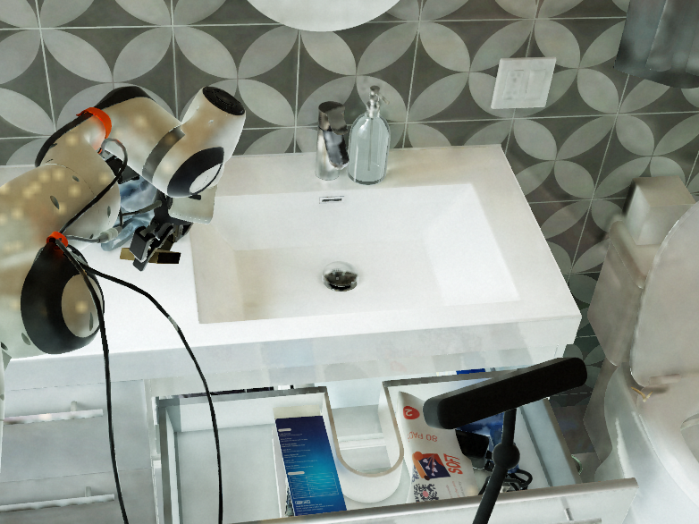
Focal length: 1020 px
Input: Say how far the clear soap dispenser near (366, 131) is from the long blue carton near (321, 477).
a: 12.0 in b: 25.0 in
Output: b: 25.0 in
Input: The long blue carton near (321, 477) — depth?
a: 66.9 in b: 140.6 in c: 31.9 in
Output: a: 66.9 in
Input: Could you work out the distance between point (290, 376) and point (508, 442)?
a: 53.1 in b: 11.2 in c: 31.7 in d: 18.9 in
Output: c: 31.7 in
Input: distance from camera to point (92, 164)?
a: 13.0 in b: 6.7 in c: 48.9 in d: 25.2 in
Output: c: 48.9 in
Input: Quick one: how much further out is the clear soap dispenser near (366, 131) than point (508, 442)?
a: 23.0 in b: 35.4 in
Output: b: 35.4 in
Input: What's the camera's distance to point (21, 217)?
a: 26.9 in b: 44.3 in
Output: b: 44.3 in
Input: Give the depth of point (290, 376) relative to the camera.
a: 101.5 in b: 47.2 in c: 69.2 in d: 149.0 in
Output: c: 69.2 in
